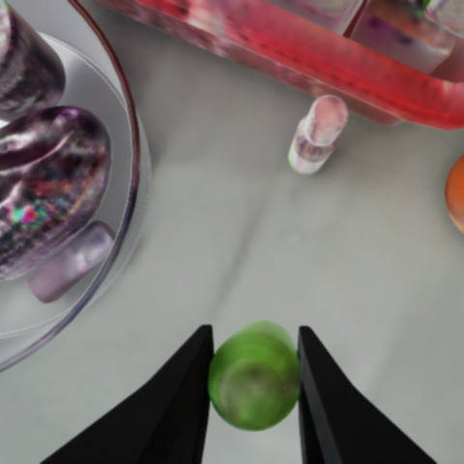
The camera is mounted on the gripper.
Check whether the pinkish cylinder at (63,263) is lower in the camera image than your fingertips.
No.

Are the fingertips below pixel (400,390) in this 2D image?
No.

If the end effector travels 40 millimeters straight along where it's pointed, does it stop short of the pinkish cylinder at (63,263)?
Yes.

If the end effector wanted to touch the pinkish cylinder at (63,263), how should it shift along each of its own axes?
Left by 103 millimeters, down by 27 millimeters, forward by 83 millimeters.

